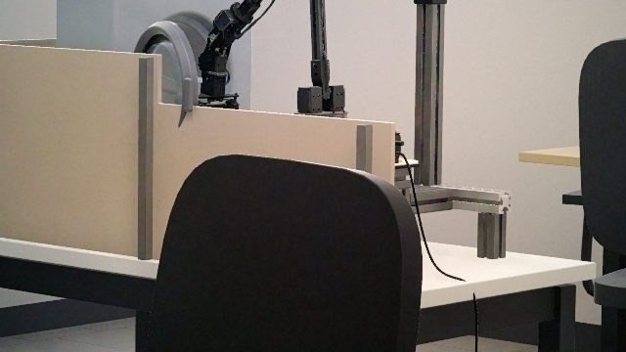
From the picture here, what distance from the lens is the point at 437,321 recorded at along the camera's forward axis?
4138mm

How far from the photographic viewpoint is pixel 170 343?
9.624 feet

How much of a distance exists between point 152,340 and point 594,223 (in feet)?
10.934

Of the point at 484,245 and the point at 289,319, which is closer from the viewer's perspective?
the point at 289,319

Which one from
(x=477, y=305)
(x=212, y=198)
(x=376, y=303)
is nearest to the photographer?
(x=376, y=303)

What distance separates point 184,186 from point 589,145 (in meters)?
3.292

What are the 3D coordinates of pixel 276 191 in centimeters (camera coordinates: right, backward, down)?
(-4.2, -280.4, 1.7)

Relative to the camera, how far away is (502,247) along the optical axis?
4.448 m

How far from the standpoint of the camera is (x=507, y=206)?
444.2cm

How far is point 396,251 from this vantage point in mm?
2629

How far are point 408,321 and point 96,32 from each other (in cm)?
197.9

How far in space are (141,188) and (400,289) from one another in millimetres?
1782

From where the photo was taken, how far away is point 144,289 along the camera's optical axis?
14.484 ft

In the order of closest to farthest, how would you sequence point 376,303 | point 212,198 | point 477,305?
point 376,303, point 212,198, point 477,305

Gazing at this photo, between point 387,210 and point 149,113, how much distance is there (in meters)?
1.737

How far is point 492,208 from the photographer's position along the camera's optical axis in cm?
443.2

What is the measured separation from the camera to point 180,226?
115.85 inches

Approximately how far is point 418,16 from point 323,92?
0.264 meters

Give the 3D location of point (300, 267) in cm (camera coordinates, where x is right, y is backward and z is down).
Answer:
(-1.4, -275.5, 10.3)

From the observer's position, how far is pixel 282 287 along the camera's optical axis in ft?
9.111

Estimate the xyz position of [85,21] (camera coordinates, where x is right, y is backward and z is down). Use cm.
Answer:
(-42.0, -450.8, -28.6)

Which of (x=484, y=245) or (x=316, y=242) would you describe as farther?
(x=484, y=245)

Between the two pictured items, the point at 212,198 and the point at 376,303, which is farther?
the point at 212,198
